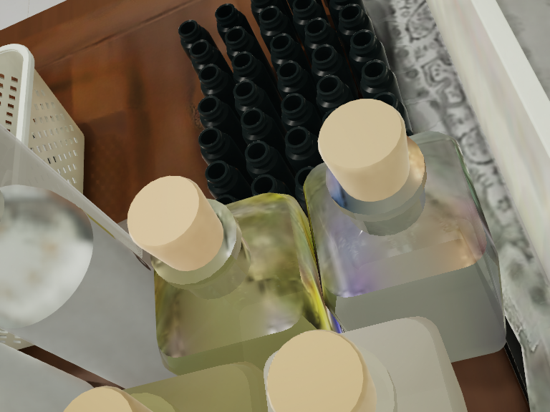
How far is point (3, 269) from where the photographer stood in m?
0.239

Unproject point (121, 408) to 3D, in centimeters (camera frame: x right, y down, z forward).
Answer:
(-4.3, 5.7, 18.8)

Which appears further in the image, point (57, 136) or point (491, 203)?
point (57, 136)

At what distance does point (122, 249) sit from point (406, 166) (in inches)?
5.40

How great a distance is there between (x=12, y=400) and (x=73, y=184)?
0.572 ft

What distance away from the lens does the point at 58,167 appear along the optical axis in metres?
0.416

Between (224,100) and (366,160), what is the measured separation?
188 mm

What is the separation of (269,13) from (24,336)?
0.724ft

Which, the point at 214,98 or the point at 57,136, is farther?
the point at 57,136

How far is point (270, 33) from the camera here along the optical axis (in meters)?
0.378

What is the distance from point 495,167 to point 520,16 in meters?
0.104

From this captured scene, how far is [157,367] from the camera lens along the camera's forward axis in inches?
12.70

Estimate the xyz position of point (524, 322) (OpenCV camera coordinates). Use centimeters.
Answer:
(10.8, 5.1, 28.8)

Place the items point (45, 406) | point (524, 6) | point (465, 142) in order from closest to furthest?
point (45, 406) → point (465, 142) → point (524, 6)

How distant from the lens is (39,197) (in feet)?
0.835

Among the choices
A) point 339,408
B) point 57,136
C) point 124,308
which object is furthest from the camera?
point 57,136

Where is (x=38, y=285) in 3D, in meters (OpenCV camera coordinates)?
(-0.087, 0.029, 0.245)

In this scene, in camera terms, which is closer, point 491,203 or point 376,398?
point 376,398

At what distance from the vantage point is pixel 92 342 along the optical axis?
282mm

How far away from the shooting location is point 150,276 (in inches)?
12.15

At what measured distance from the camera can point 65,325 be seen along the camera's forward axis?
0.868 feet

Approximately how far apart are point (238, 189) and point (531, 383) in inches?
6.40

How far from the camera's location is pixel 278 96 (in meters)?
0.390
